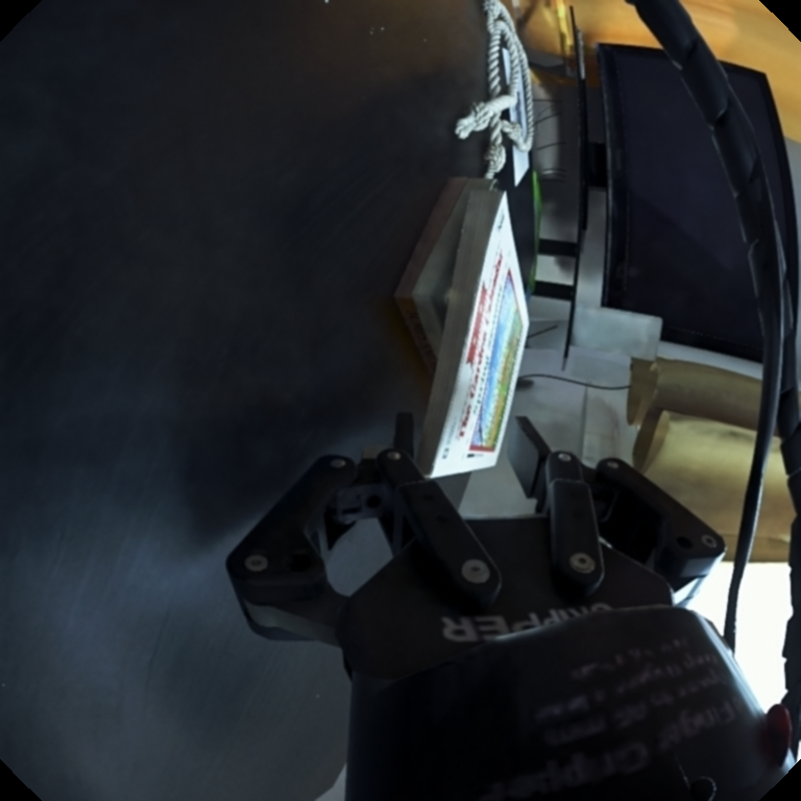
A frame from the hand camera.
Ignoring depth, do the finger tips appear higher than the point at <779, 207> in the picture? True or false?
false
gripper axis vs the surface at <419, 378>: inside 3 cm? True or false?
true
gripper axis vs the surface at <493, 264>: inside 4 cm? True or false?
false
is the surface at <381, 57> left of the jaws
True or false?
true
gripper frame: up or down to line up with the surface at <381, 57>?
up
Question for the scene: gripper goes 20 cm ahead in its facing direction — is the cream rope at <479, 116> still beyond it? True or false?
false
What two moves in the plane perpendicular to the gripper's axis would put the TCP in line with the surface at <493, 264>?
right: 1.7 cm, up: 7.6 cm
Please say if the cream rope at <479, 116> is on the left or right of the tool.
right
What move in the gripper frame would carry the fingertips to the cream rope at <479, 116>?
right: 2.6 cm, up: 18.3 cm, forward: 10.1 cm
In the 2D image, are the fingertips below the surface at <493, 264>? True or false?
true
